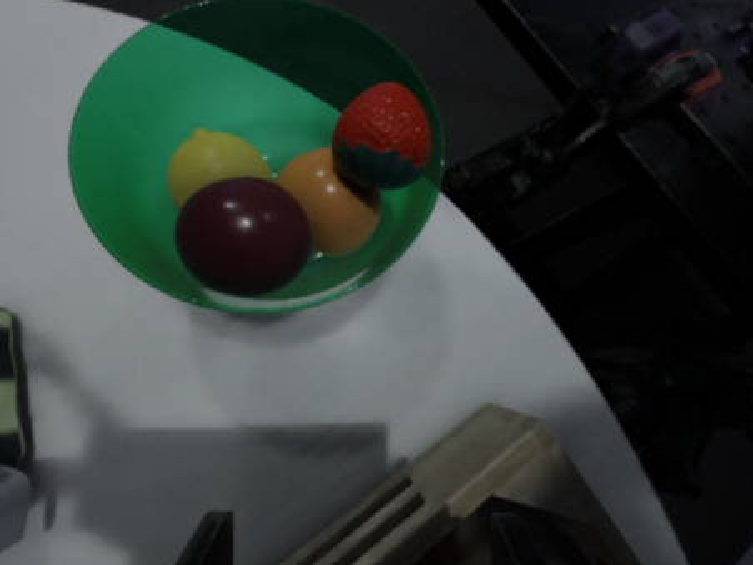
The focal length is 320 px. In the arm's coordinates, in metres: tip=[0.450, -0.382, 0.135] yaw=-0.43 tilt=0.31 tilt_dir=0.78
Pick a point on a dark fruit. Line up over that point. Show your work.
Dark fruit: at (262, 254)
Spot straight below the gripper: (342, 438)
Error right in the image ~ -0.036 m
Error up in the image ~ 0.081 m
Image right, in the arm's axes = (cos(yaw), sin(yaw)) = (cos(-0.43), sin(-0.43)) = (0.909, -0.417)
Image up, in the arm's axes = (-sin(yaw), cos(yaw)) = (0.417, 0.909)
Move = error right * image right + error up * image up = -0.036 * (0.909, -0.417) + 0.081 * (0.417, 0.909) = (0.001, 0.089) m
New position = tip + move = (0.450, -0.382) + (0.001, 0.089) = (0.451, -0.293) m
Length of the move = sqrt(0.001**2 + 0.089**2) = 0.089 m
Lined up before moving (within 0.02 m)? 0.089 >= 0.02, so no
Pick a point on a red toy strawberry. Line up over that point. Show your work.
Red toy strawberry: at (364, 147)
Spot straight below the gripper: (342, 438)
Error right in the image ~ 0.001 m
Error up in the image ~ 0.127 m
Image right, in the arm's axes = (cos(yaw), sin(yaw)) = (cos(-0.43), sin(-0.43)) = (0.909, -0.417)
Image up, in the arm's axes = (-sin(yaw), cos(yaw)) = (0.417, 0.909)
Move = error right * image right + error up * image up = 0.001 * (0.909, -0.417) + 0.127 * (0.417, 0.909) = (0.054, 0.115) m
New position = tip + move = (0.450, -0.382) + (0.054, 0.115) = (0.504, -0.267) m
Length of the move = sqrt(0.054**2 + 0.115**2) = 0.127 m
Lined up before moving (within 0.02 m)? 0.127 >= 0.02, so no
